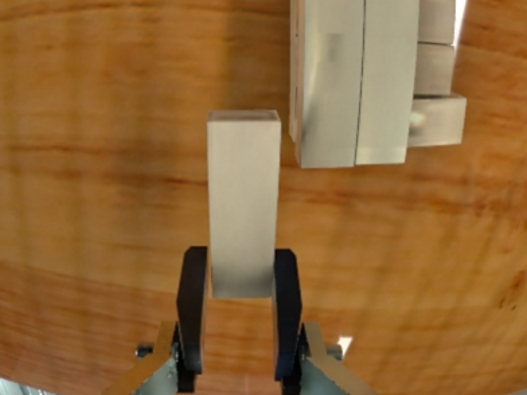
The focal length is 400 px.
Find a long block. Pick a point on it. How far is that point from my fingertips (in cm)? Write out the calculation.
Where the fingertips would meet: at (241, 264), depth ≈ 15.9 cm
Long block: at (241, 133), depth ≈ 12.8 cm
Ahead = object depth − fingertip depth = 12.8 − 15.9 = -3.1 cm
Right of the fingertips ≈ -0.1 cm
Down from the fingertips ≈ -5.3 cm
Straight-line distance = √(ahead² + right² + down²) = √((-3.1)² + (-0.1)² + (-5.3)²) = 6.1 cm
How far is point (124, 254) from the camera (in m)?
0.23
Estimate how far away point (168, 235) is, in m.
0.23
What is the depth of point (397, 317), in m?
0.26
